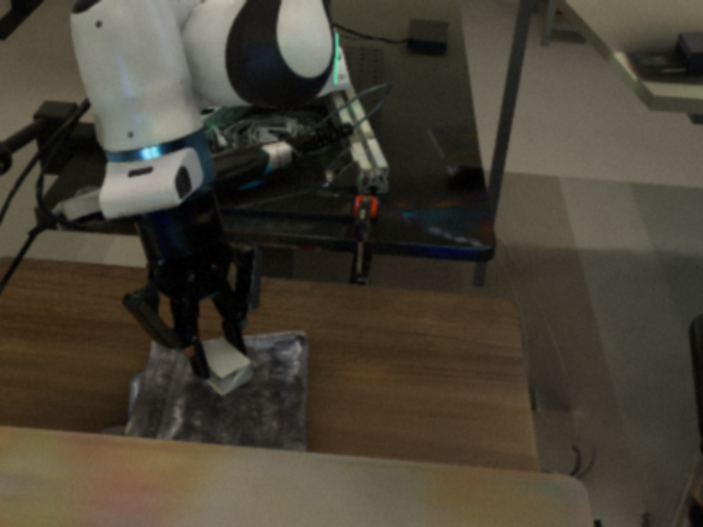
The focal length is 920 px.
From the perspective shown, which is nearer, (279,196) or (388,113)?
(279,196)

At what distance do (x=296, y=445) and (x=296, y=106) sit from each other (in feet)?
1.01

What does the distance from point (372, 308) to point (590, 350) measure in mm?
1211

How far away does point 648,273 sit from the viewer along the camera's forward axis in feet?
7.95

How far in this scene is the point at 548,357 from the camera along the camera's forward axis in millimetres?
2113

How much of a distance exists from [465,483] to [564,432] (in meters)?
1.29

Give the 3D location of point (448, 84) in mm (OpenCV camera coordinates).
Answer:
(172, -317, 1614)

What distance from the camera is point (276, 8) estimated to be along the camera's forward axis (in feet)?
2.41

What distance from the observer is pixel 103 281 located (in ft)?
3.54

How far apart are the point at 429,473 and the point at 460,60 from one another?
115.4 centimetres

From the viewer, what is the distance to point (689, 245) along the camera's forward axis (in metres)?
2.55

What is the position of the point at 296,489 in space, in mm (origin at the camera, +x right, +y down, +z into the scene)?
(-40, 167, 676)

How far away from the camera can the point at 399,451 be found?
0.89 m

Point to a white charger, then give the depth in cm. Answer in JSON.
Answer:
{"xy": [223, 374], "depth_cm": 85.1}

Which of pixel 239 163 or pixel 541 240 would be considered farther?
pixel 541 240

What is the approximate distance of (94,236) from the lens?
2411 millimetres

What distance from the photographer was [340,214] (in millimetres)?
1198

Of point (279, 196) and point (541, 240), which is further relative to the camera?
point (541, 240)
